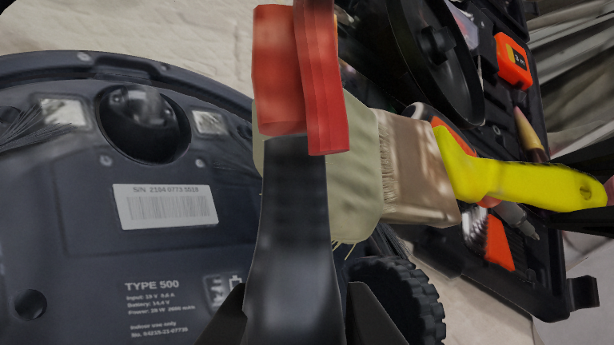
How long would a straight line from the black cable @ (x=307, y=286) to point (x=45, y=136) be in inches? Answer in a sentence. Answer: That's roughly 8.3 inches.
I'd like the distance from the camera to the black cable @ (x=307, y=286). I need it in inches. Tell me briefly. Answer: About 3.7 inches from the camera.
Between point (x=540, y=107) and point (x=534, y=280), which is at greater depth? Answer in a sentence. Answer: That's point (x=540, y=107).
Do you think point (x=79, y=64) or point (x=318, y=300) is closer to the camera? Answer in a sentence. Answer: That would be point (x=318, y=300).
